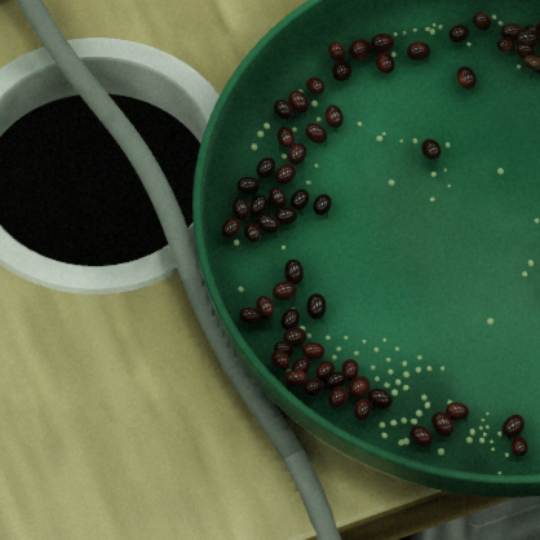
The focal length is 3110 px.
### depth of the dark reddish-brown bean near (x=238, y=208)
Around 0.955m

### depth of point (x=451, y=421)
Around 0.924m

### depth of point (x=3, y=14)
Around 0.997m

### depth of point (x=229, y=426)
Around 0.930m

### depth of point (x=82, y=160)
Around 1.898m

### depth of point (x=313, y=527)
Around 0.915m

